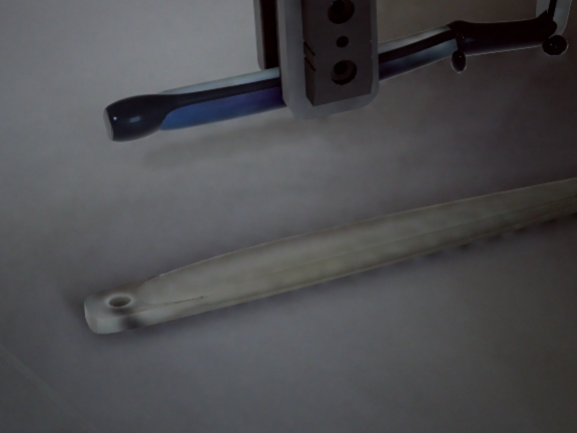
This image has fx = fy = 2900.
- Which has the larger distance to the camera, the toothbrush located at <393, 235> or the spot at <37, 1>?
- The spot at <37, 1>
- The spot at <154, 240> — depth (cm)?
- Approximately 65.7cm
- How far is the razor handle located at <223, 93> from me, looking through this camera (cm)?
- Approximately 66.8cm
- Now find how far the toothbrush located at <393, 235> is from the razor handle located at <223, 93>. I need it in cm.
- Approximately 5.8cm
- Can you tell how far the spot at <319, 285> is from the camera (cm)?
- Approximately 63.8cm
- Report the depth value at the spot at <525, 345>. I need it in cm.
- Approximately 61.5cm
